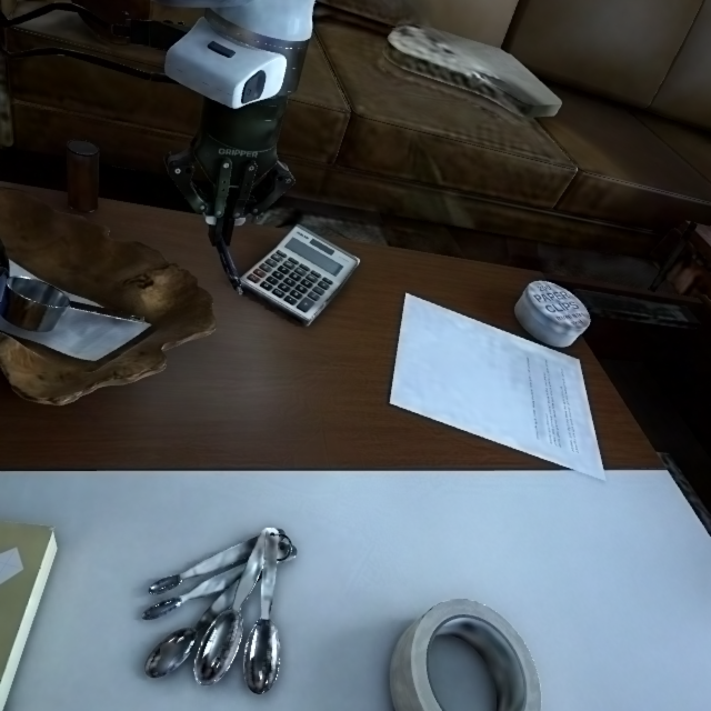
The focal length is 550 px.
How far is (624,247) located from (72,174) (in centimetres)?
149.4

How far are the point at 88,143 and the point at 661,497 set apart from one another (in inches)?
31.53

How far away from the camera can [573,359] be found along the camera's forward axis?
81.5 cm

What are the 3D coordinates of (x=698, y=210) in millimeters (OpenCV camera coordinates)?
(975, -412, 1579)

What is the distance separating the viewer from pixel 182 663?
391 millimetres

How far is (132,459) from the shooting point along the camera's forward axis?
0.48m

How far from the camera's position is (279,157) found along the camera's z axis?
1171 millimetres

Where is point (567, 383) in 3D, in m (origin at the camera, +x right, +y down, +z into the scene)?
(0.293, 0.039, 0.769)

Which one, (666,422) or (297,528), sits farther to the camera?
(666,422)

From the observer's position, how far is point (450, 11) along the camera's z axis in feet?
5.03

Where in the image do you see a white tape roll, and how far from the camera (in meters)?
(483, 638), 0.454 meters

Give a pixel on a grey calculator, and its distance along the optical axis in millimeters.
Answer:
[297, 271], 711 millimeters

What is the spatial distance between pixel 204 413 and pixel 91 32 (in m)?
0.82

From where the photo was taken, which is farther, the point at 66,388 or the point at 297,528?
the point at 297,528

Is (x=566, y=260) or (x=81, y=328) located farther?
(x=566, y=260)

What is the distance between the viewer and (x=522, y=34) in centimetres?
162.7

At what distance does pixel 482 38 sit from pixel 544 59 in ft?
0.70

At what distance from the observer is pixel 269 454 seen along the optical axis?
53.1cm

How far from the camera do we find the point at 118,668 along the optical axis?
37.7 cm

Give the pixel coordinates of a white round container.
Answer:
[547, 338]

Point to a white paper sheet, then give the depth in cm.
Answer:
(538, 412), 70.6 cm
